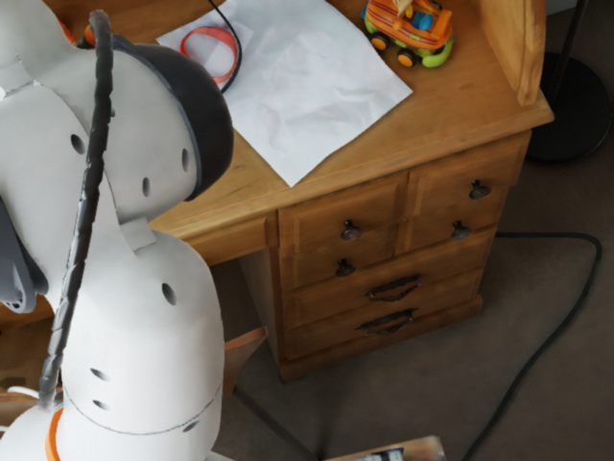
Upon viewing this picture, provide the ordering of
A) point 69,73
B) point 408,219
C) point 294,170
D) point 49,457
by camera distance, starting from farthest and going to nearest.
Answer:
point 408,219 > point 294,170 > point 49,457 > point 69,73

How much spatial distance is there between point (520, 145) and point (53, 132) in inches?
38.85

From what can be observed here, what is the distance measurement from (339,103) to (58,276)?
87.1 centimetres

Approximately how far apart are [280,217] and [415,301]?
1.725 ft

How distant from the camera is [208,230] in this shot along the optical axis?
1535 millimetres

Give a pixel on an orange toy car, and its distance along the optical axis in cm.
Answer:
[423,33], 155.5 cm

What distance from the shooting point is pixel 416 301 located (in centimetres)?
202.5

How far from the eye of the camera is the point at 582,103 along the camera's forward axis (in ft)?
7.818

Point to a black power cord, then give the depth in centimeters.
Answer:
[237, 66], 154.7 centimeters

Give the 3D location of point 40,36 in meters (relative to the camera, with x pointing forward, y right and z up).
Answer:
(0.781, -0.172, 0.125)

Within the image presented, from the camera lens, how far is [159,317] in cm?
73.1

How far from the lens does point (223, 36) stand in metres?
1.593

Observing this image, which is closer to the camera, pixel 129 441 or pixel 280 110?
pixel 129 441

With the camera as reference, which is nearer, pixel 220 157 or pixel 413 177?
pixel 220 157

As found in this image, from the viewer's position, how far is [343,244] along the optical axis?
171.4cm

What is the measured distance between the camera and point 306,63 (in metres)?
1.583

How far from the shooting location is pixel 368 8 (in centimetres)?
157.5

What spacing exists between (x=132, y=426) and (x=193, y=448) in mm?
62

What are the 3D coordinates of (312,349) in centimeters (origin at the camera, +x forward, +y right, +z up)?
(205.6, 0.9, -20.1)
